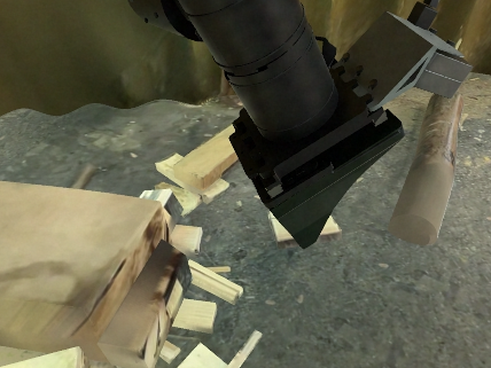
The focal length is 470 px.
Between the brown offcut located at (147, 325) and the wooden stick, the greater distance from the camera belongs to the wooden stick.
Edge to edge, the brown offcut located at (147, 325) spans 3.9 centimetres.
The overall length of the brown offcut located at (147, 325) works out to 8.5 centimetres.
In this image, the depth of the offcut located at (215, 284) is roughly 35.7 centimetres.
